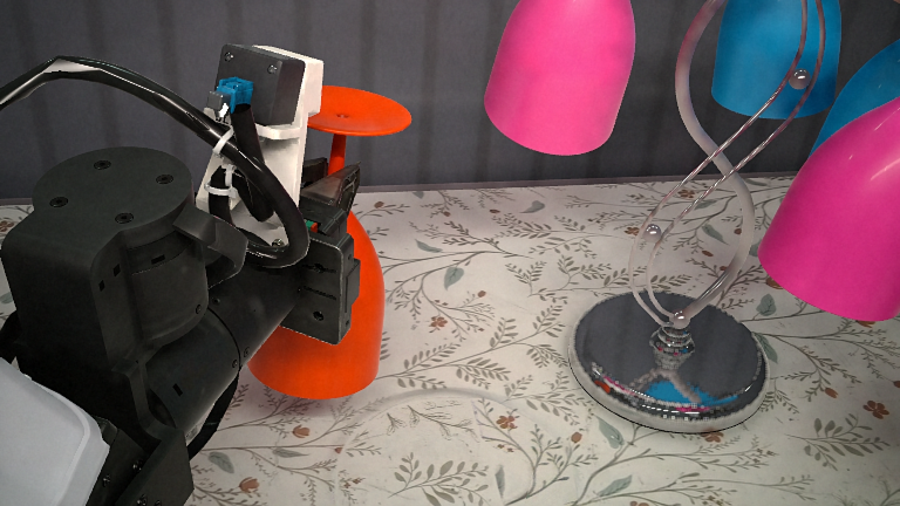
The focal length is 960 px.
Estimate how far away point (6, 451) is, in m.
0.287
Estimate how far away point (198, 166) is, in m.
0.889
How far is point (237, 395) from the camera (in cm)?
65.4
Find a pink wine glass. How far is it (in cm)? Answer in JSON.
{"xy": [550, 48], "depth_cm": 53.0}
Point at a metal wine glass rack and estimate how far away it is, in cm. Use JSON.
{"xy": [643, 364], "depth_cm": 67.3}
